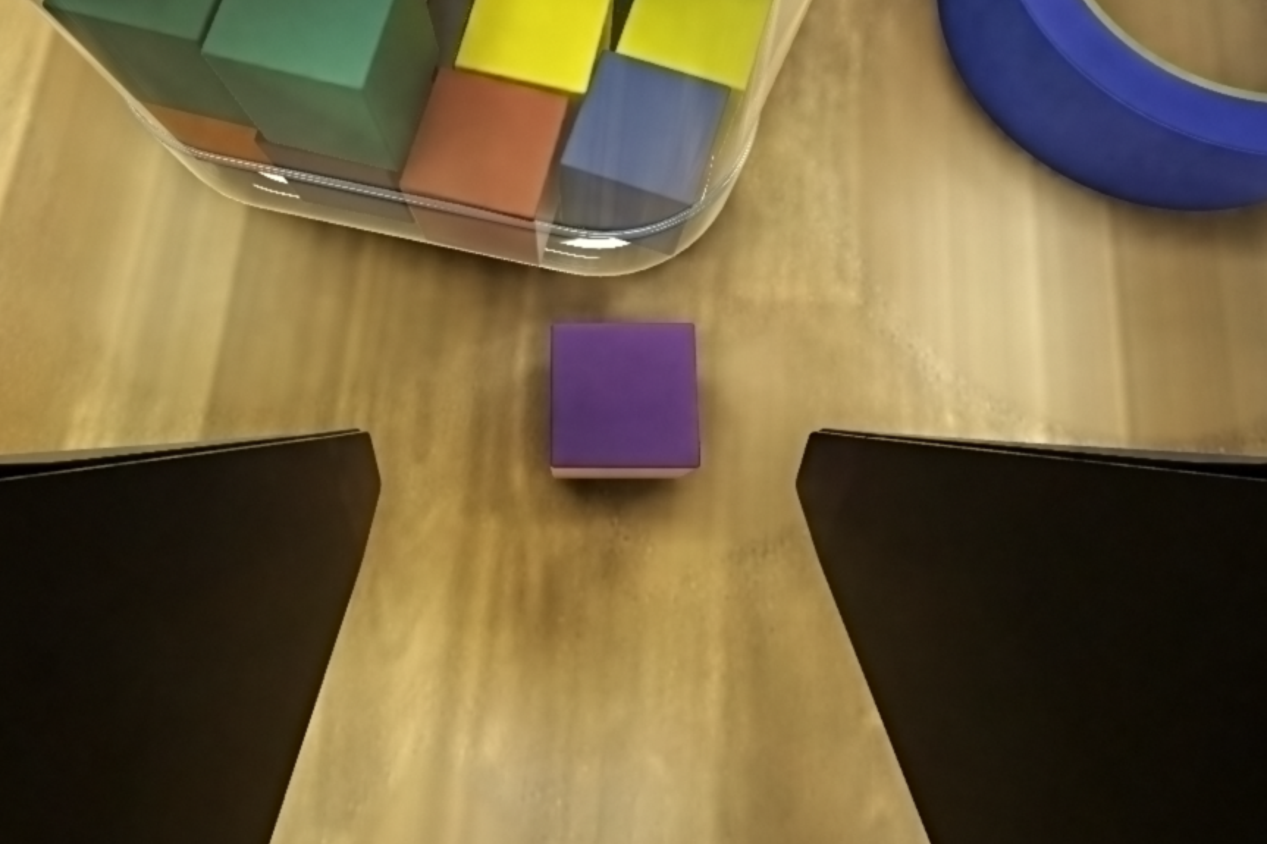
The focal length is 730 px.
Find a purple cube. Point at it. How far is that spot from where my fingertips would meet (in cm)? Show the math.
Where the fingertips would meet: at (589, 455), depth ≈ 10.7 cm
Purple cube: at (602, 385), depth ≈ 12.5 cm
Forward = object depth - fingertip depth = 12.5 - 10.7 = 1.8 cm
Right of the fingertips ≈ 0.3 cm
Down from the fingertips ≈ -1.0 cm
Total distance = √(forward² + right² + down²) = √(1.8² + 0.3² + (-1.0)²) = 2.1 cm
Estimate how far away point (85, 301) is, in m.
0.156
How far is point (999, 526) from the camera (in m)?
0.061
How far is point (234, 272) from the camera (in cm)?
15.7
